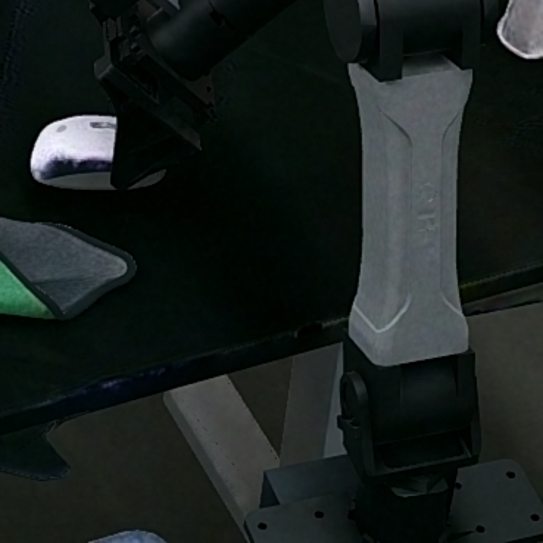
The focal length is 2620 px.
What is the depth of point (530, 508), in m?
1.759
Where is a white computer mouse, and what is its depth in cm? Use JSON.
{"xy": [81, 150], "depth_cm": 192.1}
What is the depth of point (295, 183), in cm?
200.5
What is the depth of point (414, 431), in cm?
166.9
